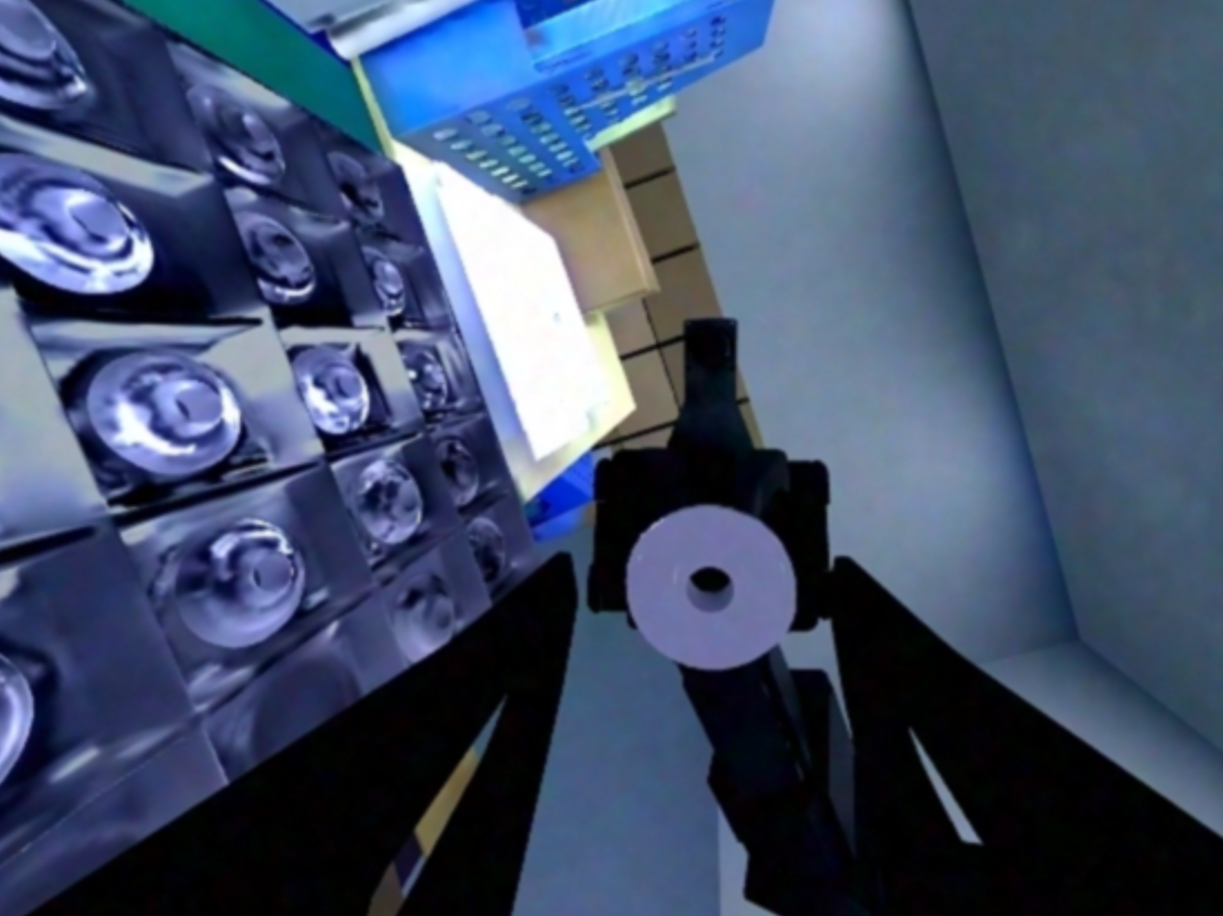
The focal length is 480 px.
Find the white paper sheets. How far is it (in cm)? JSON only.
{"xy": [525, 327], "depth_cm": 42.4}
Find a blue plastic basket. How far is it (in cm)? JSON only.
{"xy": [472, 56], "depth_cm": 36.6}
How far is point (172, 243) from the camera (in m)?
0.167
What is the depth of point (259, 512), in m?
0.168
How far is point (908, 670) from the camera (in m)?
0.064
